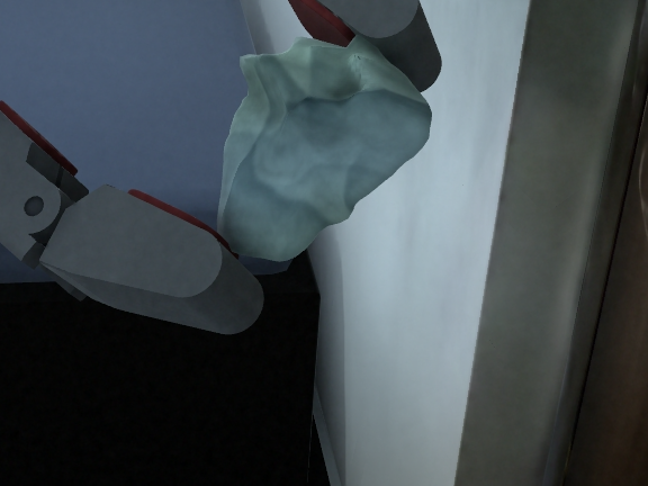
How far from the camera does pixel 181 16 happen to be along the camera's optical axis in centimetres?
196.8

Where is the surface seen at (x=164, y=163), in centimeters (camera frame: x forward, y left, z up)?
(153.2, 19.6, 9.8)

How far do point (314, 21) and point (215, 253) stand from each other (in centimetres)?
7.6

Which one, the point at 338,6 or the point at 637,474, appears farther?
the point at 637,474

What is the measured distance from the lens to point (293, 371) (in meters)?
1.574

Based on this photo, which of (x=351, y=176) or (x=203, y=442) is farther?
(x=203, y=442)

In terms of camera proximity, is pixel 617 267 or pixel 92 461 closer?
pixel 617 267

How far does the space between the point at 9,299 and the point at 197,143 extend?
1.013ft

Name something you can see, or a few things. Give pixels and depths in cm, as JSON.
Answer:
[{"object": "crumpled light blue cloth", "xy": [291, 141], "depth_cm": 32.9}]

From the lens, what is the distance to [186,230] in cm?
32.4

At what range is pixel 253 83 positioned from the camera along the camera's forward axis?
338 mm

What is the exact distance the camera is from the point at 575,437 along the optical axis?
955mm

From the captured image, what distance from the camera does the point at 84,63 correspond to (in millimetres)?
1782

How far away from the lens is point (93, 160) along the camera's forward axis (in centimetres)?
152.8

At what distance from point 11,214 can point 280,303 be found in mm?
1181

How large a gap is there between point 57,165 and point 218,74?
143.7 cm

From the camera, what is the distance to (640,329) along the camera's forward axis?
0.830 m

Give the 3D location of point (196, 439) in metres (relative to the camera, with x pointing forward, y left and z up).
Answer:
(1.605, 0.165, -0.254)
